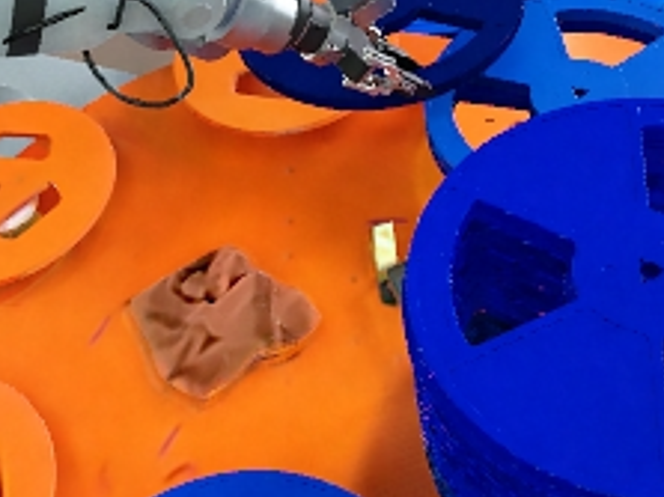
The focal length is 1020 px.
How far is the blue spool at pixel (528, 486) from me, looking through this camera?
25.6 in, roughly.
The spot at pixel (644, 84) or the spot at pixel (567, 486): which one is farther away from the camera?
My answer is the spot at pixel (644, 84).
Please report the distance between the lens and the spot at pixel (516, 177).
Close to 29.9 in.
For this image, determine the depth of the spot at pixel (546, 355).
Close to 26.2 in.
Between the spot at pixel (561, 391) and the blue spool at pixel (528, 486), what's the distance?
I get 2.5 in.
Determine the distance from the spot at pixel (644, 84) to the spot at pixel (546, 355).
Somewhere around 20.0 in.
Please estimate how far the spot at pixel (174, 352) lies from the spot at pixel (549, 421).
It's about 19.1 in.
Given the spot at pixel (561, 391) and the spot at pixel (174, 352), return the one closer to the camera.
Going with the spot at pixel (561, 391).
